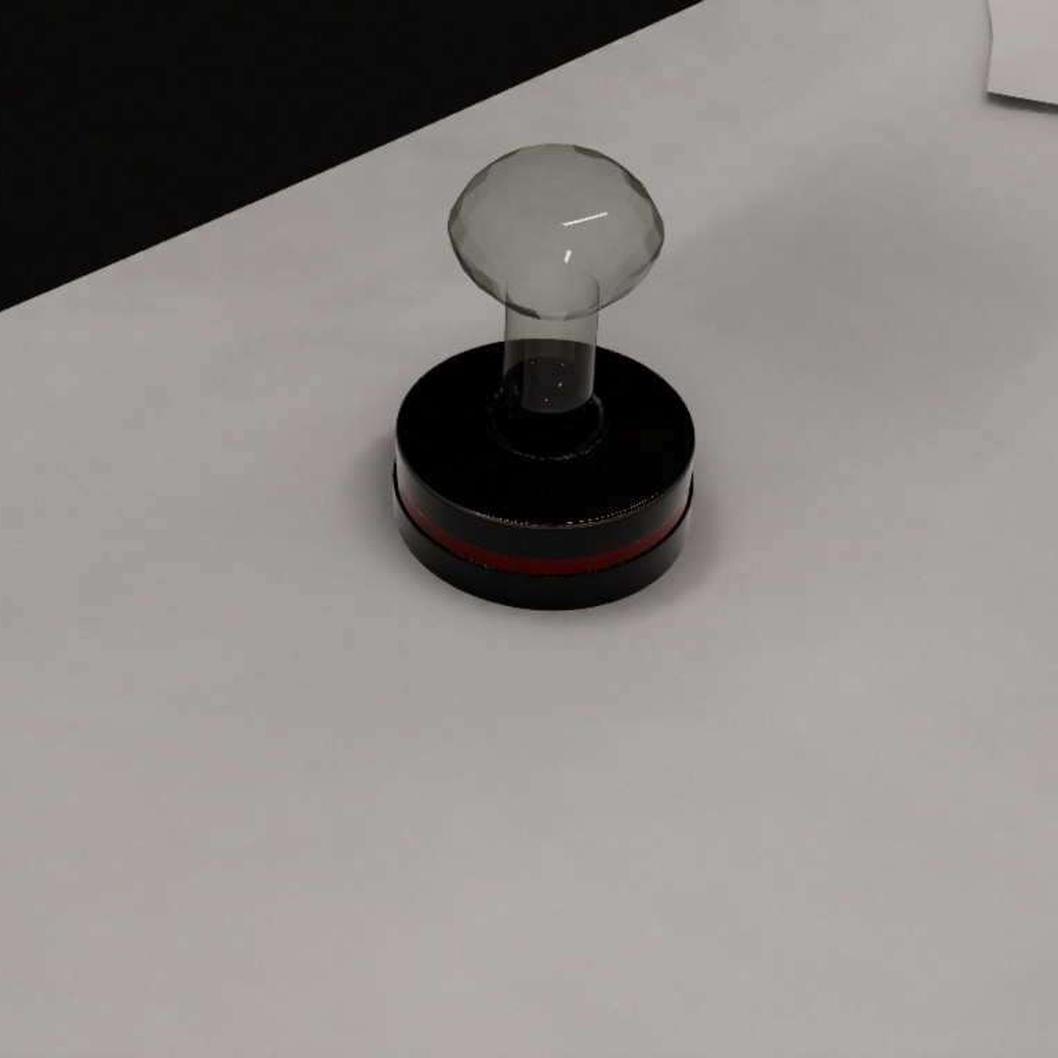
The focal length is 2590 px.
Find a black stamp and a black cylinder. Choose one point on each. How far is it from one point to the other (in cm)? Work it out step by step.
Black stamp: pixel (502, 431), depth ~ 44.5 cm
Black cylinder: pixel (646, 569), depth ~ 44.8 cm
Offset across the image ~ 3.4 cm
Depth offset = 44.8 - 44.5 = 0.3 cm
Distance = sqrt(offset across the image**2 + depth offset**2) = sqrt(3.4**2 + 0.3**2) = 3.4 cm
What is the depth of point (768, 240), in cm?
53.3
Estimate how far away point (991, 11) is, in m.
0.60
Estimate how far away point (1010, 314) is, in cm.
51.8
